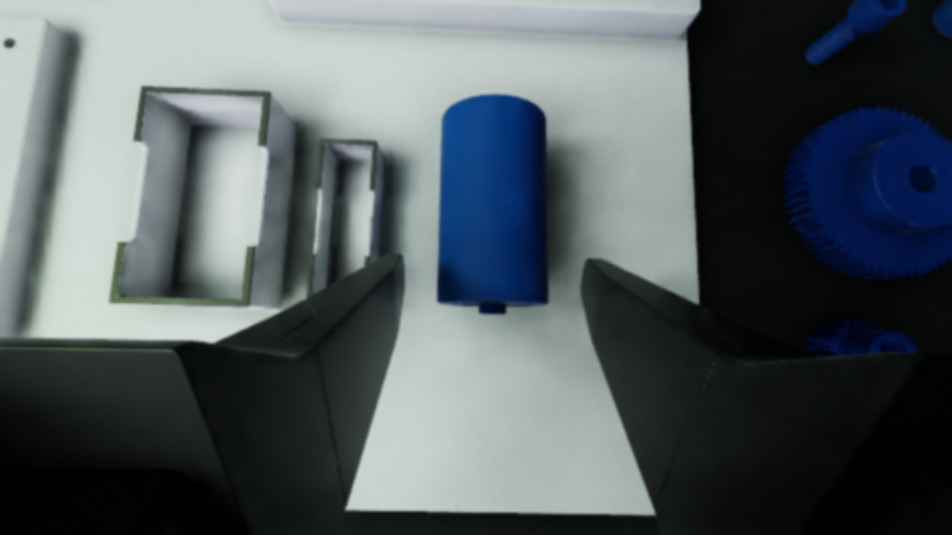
Query: Relative to my gripper, is the point at x=325, y=104 on the left or the right?
Result: Left.
Query: In the left-right direction, how far is the thick blue cylinder located at x=481, y=164 from the fingers? Measure in millimetres. Spell it out.
Result: Three millimetres left.
Query: How far across, left or right, is the point at x=505, y=54 from the jaws? Measure in millimetres. Spell it out.
Result: Seven millimetres right.
Query: sideways + vertical offset from gripper axis to the point at x=872, y=149
Measure in millimetres. Spell it out.
Result: One hundred thirty millimetres right / twenty-four millimetres up.
Query: Let me know the depth of the point at x=872, y=149. Measure in millimetres. Spell it out.
Result: One hundred thirty-eight millimetres.
